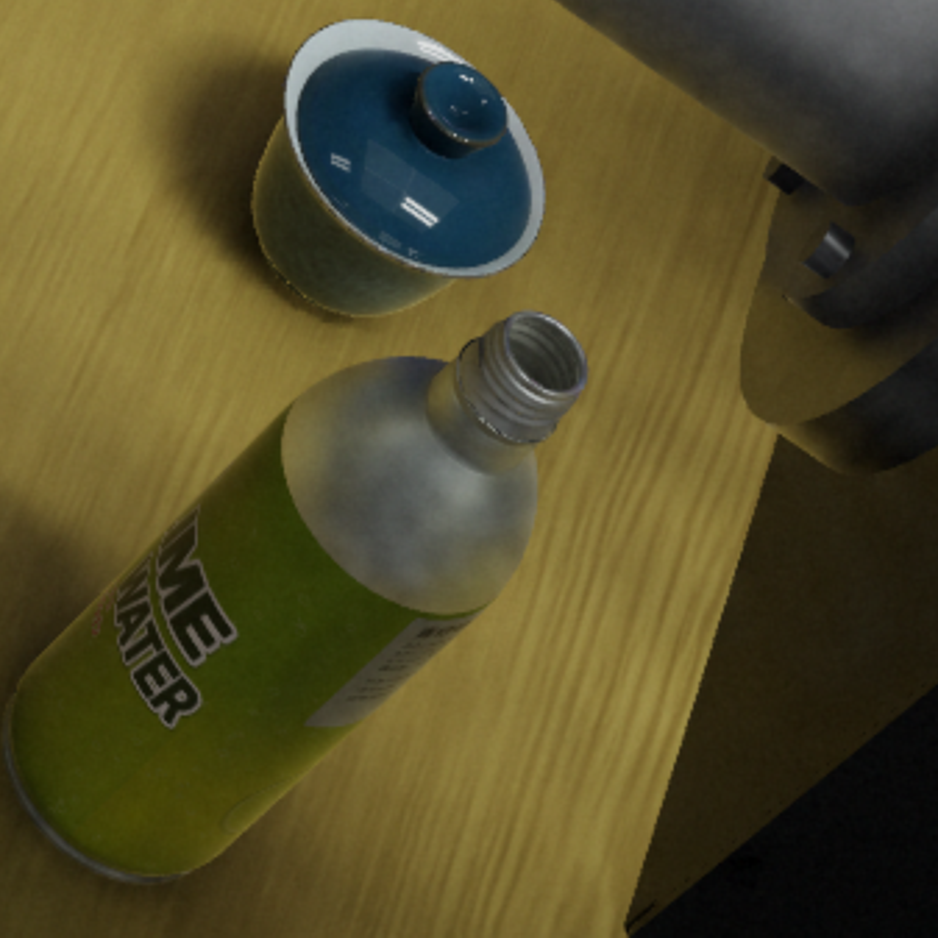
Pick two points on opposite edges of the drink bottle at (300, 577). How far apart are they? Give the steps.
True size ≈ 6.5 cm
Edges: (209, 485), (406, 683)
Apparent size = √((406 - 209)² + (683 - 485)²) = 279 px
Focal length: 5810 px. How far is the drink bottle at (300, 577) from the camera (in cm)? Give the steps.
Depth = focal length × true size / apparent size = 5810 × 6.5 / 279 = 135.4 cm
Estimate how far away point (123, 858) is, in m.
1.412
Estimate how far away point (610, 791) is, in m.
1.532
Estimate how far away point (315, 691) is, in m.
1.355
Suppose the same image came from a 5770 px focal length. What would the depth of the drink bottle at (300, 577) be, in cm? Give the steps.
Depth = focal length × true size / apparent size = 5770 × 6.5 / 279 = 134.4 cm
